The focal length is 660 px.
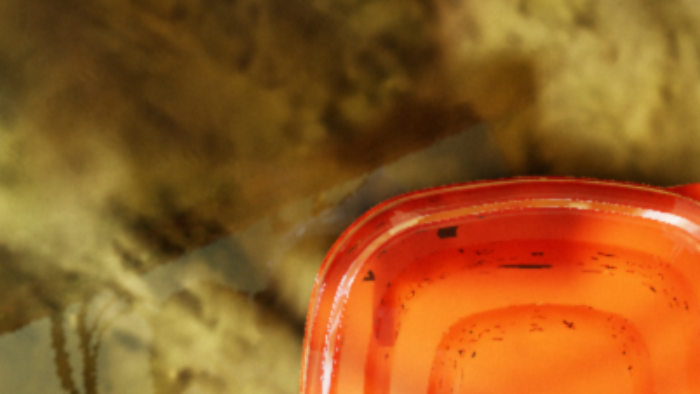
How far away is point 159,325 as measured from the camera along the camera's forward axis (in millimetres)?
222

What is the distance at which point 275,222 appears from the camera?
0.222 meters

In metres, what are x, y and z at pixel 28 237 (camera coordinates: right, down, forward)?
(-0.108, 0.014, 0.220)

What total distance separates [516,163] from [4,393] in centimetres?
19.0

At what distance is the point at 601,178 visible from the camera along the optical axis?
22.4 cm

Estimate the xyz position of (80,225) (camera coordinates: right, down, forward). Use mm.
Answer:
(-90, 10, 221)

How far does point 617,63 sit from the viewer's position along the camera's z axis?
222 mm

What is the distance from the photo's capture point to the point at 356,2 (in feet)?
0.722

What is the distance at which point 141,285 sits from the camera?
0.222m

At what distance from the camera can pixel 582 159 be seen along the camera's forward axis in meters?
0.223

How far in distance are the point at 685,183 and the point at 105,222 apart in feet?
0.642

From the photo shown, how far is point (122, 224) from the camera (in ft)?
0.725

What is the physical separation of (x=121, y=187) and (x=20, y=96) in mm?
45

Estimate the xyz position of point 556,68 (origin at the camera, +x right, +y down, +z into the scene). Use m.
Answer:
(0.069, -0.043, 0.222)

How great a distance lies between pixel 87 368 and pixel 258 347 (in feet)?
0.191

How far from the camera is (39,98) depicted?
0.719ft

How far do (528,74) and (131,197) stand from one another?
139mm

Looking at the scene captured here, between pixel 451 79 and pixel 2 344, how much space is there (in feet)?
0.577
